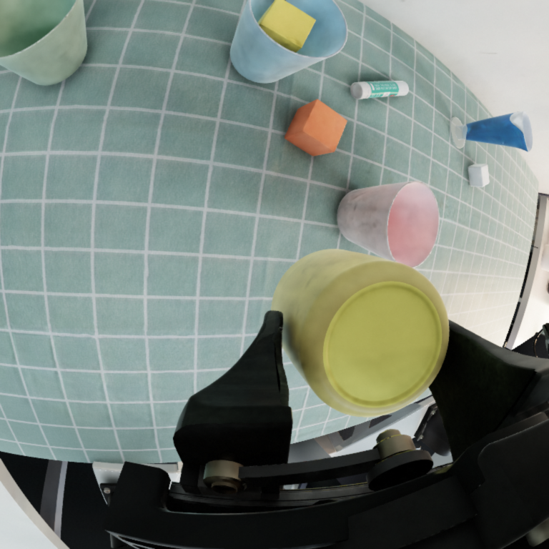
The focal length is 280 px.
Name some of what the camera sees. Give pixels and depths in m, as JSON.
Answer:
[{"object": "white block", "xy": [482, 176], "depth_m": 0.338}, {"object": "yellow cup", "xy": [347, 345], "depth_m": 0.085}, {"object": "pink cup", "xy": [385, 219], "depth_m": 0.199}, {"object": "orange block", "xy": [307, 130], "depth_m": 0.203}]

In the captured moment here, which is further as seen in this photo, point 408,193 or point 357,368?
point 408,193

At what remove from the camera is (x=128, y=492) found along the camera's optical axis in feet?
0.133

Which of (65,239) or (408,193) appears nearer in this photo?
(65,239)

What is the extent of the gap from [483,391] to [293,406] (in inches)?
11.49

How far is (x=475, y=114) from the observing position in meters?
0.339

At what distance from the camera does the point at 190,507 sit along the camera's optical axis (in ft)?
0.149

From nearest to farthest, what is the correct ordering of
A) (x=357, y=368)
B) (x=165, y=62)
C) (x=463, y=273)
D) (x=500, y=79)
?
1. (x=357, y=368)
2. (x=165, y=62)
3. (x=500, y=79)
4. (x=463, y=273)

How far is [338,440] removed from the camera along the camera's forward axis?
55.1 centimetres

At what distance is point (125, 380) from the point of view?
231mm

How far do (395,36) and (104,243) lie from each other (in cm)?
41.2

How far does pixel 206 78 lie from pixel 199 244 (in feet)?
0.481

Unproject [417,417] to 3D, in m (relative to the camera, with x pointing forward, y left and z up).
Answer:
(0.479, -0.301, -0.300)

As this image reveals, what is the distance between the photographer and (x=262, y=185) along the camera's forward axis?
0.777 ft

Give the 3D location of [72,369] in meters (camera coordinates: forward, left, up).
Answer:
(0.206, 0.193, -0.091)

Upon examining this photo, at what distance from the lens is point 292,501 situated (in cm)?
4.8

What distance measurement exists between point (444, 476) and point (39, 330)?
11.24 inches

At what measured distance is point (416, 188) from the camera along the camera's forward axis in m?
0.220
